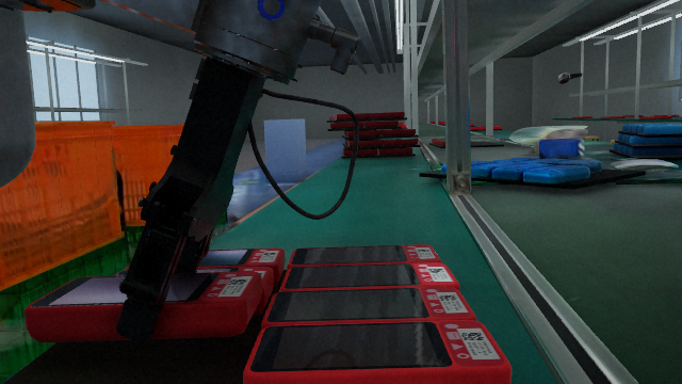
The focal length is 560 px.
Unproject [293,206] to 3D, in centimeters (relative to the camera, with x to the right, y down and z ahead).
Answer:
(-3.0, 0.9, 35.2)

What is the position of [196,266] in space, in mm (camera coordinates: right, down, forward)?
(-91, 47, 353)

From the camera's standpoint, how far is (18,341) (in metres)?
1.448

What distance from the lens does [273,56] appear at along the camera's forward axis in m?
0.284

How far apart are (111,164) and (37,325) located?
1.677 metres

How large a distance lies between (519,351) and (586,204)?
55.5 cm

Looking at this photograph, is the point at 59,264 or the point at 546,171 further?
the point at 59,264

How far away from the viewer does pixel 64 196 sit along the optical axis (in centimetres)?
159.0

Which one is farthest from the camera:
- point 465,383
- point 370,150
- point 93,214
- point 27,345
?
point 370,150

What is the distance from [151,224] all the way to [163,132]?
6.534 ft

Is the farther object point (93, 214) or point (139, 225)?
point (139, 225)

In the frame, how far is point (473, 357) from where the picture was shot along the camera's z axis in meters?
0.255

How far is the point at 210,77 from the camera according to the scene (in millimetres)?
287

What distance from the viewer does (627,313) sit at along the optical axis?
14.74 inches

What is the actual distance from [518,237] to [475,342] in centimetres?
36.7

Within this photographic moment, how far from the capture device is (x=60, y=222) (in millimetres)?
1566

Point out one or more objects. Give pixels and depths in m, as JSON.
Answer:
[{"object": "black tray", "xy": [618, 174], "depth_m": 1.042}, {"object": "terminal", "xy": [209, 315], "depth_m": 0.293}]

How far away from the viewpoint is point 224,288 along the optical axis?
317mm
